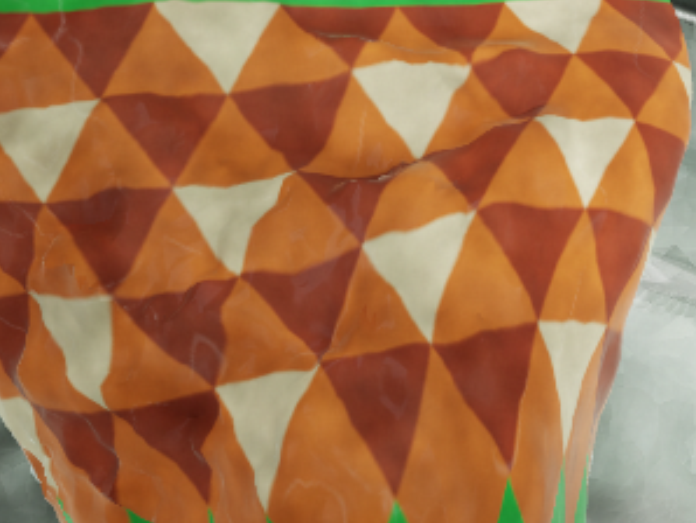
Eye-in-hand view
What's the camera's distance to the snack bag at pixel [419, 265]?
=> 14.0 centimeters
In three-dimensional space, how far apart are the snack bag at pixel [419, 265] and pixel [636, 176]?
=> 2.9 centimeters
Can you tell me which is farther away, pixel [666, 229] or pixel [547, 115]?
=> pixel [666, 229]
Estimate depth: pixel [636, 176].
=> 15.4 centimeters
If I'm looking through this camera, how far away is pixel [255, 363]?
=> 13.8 centimeters
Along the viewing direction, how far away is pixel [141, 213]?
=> 14.8 centimeters
